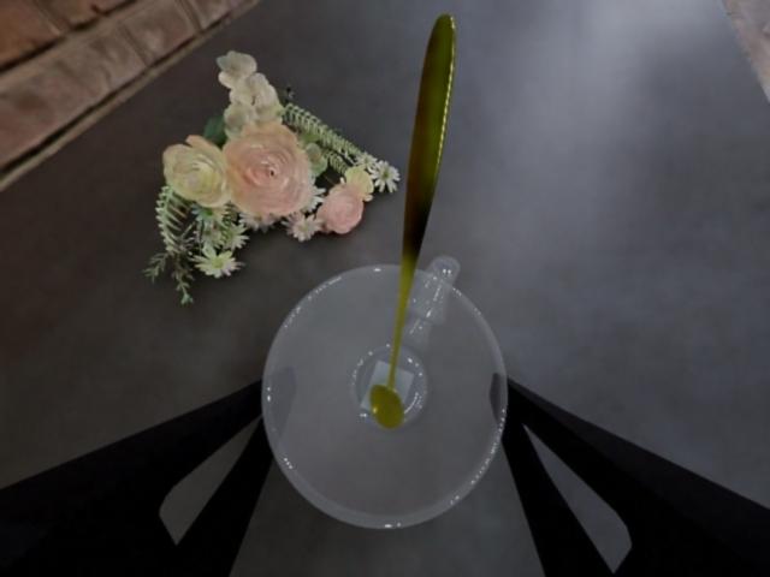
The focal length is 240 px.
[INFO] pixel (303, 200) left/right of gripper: left
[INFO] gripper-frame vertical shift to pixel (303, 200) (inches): 3.0 up
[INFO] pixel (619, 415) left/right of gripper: right
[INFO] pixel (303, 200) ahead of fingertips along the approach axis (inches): 4.5
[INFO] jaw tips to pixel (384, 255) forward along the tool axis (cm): 12.5
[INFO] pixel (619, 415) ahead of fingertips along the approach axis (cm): 3.6
